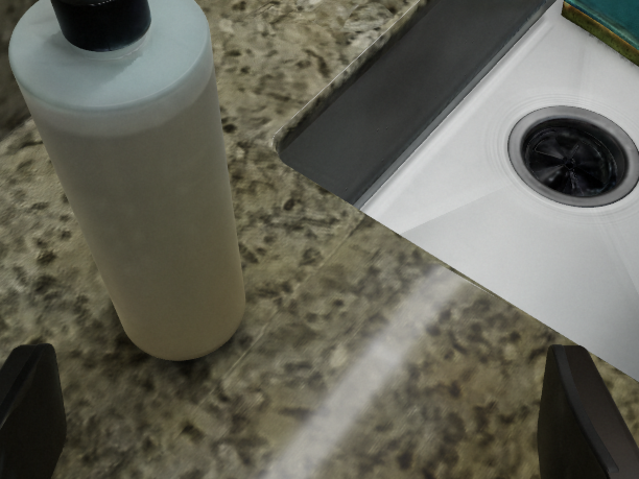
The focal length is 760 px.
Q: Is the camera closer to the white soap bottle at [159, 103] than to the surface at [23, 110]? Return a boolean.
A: true
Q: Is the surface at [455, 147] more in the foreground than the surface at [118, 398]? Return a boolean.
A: false
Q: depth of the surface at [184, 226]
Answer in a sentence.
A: Measured from the camera, the surface at [184, 226] is 27.6 centimetres away.
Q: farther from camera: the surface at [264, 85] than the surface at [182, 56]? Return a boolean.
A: true
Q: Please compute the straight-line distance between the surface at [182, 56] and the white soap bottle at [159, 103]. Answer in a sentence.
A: The actual distance between the surface at [182, 56] and the white soap bottle at [159, 103] is close to 1.7 centimetres.
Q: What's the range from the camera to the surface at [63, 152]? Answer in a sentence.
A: The range from the camera to the surface at [63, 152] is 24.1 centimetres.
